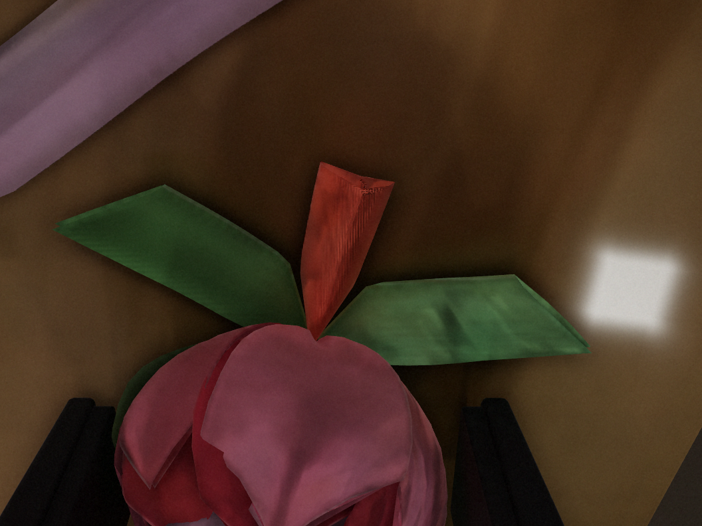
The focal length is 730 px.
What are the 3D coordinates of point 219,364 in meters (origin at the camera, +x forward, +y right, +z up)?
(0.091, -0.016, -0.013)

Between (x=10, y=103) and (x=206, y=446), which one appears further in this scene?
(x=10, y=103)

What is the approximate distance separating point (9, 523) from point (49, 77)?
0.201 feet

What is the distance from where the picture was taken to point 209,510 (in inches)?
3.47

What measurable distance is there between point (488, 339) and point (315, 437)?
0.03 meters

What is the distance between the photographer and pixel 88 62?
0.10m

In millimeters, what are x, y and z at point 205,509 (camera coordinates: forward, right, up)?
(89, -18, -30)

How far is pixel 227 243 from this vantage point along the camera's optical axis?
0.11 metres

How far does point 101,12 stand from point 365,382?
0.06 metres

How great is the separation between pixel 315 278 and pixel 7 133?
0.05m

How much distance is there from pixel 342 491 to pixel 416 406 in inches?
0.73

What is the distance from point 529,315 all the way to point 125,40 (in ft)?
0.23

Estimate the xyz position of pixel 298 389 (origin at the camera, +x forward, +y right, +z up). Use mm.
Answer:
(86, -6, -15)

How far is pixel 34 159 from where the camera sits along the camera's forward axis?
110mm

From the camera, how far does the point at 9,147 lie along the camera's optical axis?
0.11m

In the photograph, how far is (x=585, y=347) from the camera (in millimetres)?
103

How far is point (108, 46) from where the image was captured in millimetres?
103

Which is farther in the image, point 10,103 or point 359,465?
point 10,103

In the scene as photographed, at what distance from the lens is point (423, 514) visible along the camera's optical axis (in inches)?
3.72

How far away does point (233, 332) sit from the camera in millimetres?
99

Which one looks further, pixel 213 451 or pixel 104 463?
pixel 104 463
